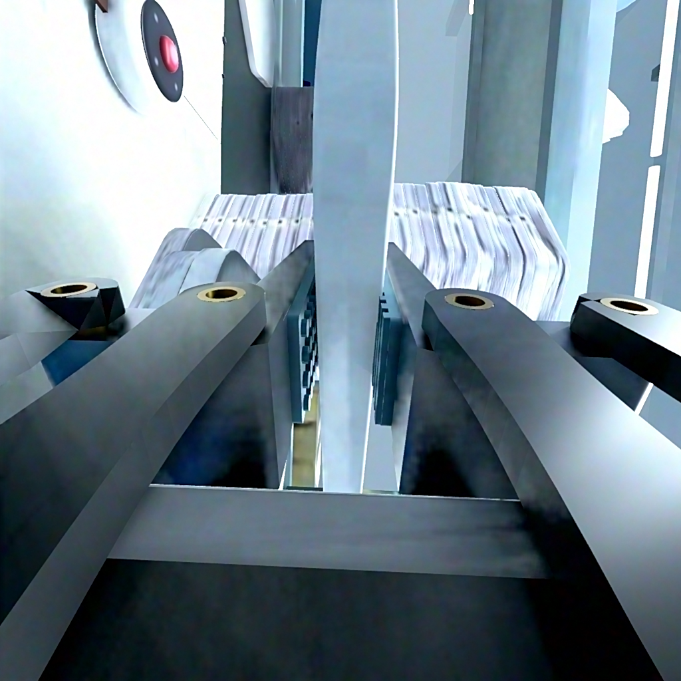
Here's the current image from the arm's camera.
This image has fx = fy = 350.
<question>What's the range from the camera to the dark conveyor belt at (249, 98) (metres)? Format: JSON</question>
<answer>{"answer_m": 0.635}</answer>
<question>Based on this photo, what's the distance between point (325, 82) and the dark conveyor belt at (249, 98) (metres)? Format: JSON</question>
<answer>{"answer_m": 0.725}</answer>
<question>Camera distance of point (46, 350) (metres)? Format: JSON</question>
<answer>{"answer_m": 0.038}</answer>
<question>Report the depth value at point (76, 253). [metres] Format: JSON</question>
<answer>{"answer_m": 0.247}</answer>
